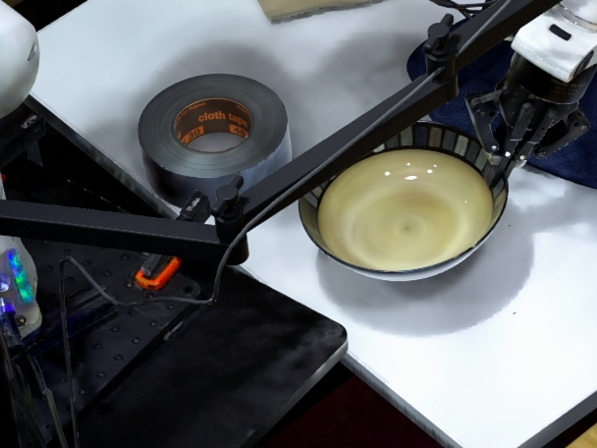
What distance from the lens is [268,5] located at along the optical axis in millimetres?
4504

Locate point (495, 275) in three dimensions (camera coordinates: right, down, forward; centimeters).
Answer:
(18.8, 4.9, 422.5)

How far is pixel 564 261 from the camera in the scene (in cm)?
423.0

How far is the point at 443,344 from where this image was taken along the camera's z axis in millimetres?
4168

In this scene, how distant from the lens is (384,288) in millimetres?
4225

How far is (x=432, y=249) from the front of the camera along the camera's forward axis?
13.726ft

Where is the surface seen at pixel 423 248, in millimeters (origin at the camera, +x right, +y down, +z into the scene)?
(119, 23, 4186)

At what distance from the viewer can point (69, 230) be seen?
3.538 metres

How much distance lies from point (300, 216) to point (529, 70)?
26.3 cm

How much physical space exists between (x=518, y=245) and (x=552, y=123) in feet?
0.496

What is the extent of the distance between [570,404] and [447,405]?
0.115 meters

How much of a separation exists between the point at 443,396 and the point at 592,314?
0.171 metres

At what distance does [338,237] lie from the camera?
4.201 metres

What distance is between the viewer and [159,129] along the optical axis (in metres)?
4.331

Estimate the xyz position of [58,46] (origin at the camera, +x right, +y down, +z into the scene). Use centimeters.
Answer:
(-24.4, -18.0, 449.5)

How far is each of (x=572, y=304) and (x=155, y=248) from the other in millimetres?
761

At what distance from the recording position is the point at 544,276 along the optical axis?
4218 millimetres
